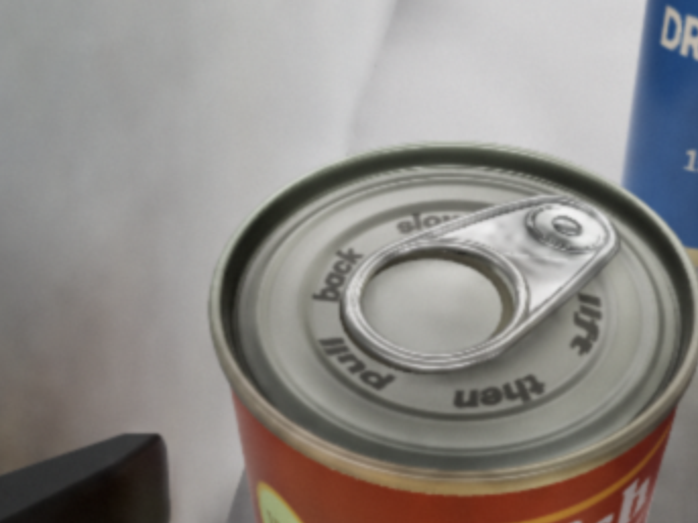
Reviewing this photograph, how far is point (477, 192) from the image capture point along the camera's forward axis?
0.399 ft

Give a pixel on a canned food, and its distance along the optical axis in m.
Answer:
(475, 371), 0.099 m

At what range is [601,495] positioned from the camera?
9.3cm

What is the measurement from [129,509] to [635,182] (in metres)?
0.18

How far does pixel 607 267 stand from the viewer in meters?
0.11

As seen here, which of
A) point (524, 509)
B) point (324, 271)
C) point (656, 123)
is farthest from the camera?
point (656, 123)

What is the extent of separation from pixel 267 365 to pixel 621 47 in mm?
276

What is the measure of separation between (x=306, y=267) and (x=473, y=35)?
0.26m

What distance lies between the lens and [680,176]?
220 millimetres

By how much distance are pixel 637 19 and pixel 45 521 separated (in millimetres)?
332

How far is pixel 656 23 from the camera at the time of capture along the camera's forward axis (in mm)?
209

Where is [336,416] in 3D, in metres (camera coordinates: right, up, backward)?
(-0.001, -0.015, -0.095)

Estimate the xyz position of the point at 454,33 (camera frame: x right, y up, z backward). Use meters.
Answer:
(0.040, 0.086, -0.352)

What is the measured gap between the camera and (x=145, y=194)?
0.14 metres

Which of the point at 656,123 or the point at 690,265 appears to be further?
the point at 656,123

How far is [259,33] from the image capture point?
0.615 ft

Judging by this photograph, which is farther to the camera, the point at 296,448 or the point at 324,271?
the point at 324,271

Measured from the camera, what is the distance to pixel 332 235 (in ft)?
0.38
